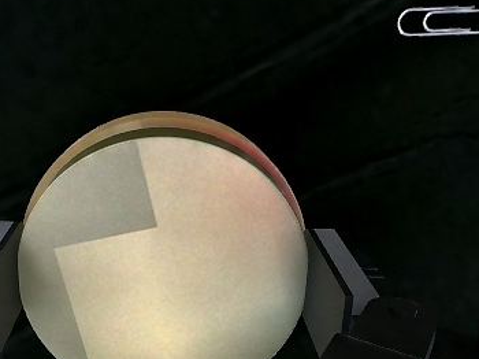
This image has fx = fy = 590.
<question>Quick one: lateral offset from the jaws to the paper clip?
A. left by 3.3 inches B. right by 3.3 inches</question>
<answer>B.</answer>
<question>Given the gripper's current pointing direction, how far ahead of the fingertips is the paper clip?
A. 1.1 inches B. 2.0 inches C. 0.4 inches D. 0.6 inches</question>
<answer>A.</answer>
